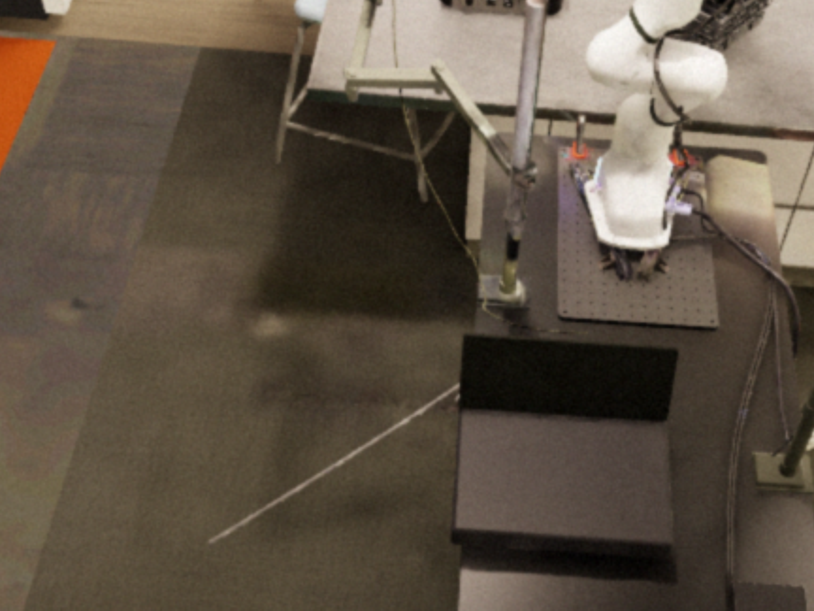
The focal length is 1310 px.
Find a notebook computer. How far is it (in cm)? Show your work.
Position in the image: (551, 423)
Opposite edges: (456, 438), (668, 452)
Size in pixels = sqrt((668 - 456)^2 + (452 - 438)^2) = 212 px
Physical size ≈ 36.0 cm
Depth = focal length * physical size / size in pixels = 1310 * 36.0 / 212 = 222.5 cm
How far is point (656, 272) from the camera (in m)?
2.54
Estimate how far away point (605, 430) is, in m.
2.23
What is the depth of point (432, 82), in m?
2.36
